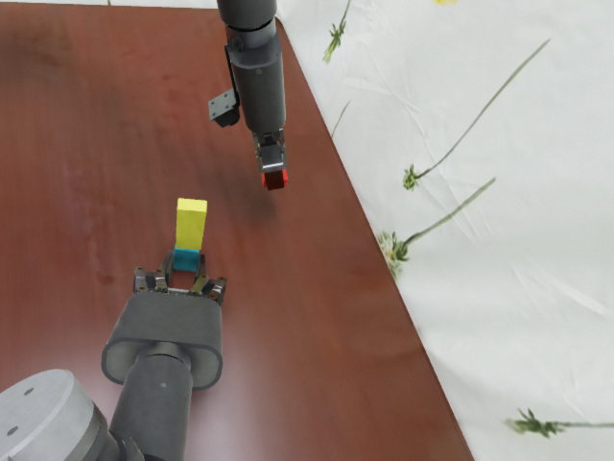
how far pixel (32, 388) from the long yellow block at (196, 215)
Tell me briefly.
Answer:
About 26.3 cm, straight-line.
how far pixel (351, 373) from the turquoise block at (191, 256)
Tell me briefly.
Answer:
About 24.3 cm, straight-line.
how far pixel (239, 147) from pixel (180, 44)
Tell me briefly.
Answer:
About 24.2 cm, straight-line.
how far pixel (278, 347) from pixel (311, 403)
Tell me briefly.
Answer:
About 7.5 cm, straight-line.
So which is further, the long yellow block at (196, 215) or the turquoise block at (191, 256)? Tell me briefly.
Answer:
The turquoise block, I'd say.
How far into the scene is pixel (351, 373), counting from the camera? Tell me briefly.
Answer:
Around 53.8 cm.
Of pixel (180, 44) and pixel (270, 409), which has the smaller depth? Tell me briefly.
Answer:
Pixel (270, 409), it seems.
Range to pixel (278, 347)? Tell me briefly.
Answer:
52.8 cm or so.
